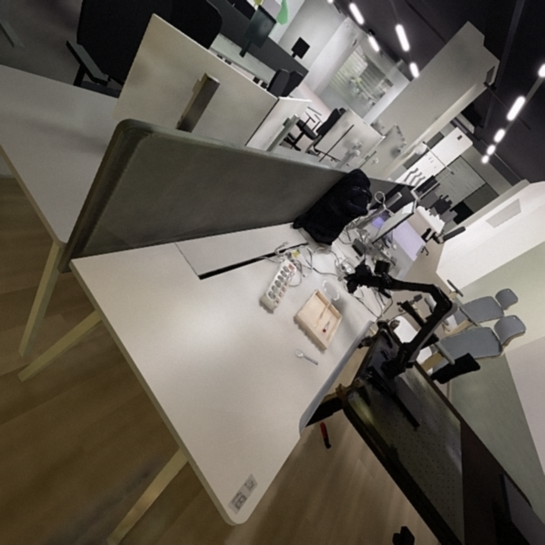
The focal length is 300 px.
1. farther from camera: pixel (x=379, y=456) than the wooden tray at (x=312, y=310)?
No.
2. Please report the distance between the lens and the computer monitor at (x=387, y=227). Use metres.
Looks like 2.31 m.
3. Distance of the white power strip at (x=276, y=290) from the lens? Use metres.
Roughly 1.22 m.
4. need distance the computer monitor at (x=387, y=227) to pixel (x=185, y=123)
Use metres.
I'd say 1.71 m.
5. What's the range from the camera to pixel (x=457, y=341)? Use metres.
It's roughly 2.66 m from the lens.
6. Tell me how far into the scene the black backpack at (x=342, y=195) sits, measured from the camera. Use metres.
It's about 1.66 m away.
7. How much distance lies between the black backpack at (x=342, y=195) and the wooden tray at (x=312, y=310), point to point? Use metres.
About 0.70 m, straight-line.
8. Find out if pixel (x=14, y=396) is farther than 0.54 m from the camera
Yes.
